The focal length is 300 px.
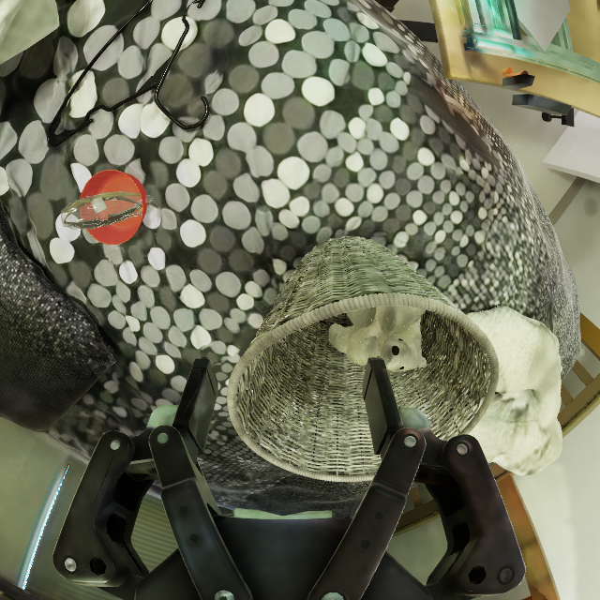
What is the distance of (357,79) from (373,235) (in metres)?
0.251

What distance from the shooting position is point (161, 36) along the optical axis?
0.260m

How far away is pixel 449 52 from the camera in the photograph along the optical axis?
0.284 meters

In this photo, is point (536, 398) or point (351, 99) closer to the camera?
point (351, 99)

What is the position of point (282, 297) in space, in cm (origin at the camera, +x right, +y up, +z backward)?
(-1.8, 0.2, -30.4)

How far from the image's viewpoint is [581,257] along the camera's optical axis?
0.929 meters

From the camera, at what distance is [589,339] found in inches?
26.47

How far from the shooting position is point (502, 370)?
1.702 feet

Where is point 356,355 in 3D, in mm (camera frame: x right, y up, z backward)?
(76, -75, -387)

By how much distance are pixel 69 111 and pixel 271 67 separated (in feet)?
1.088

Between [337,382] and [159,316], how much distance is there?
0.338 metres

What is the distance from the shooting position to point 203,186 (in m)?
0.397

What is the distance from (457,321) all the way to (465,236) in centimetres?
32.7

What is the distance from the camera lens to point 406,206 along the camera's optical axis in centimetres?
42.9

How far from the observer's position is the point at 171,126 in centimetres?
34.6

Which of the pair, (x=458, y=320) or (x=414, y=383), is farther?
(x=414, y=383)
